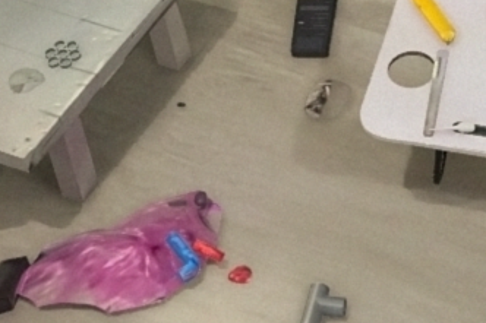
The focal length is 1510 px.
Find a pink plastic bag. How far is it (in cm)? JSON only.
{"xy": [116, 274], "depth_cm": 258.2}
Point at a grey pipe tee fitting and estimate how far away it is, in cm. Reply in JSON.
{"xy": [316, 303], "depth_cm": 253.4}
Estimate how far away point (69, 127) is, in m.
2.610
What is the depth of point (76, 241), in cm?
262.5
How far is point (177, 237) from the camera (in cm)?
263.2
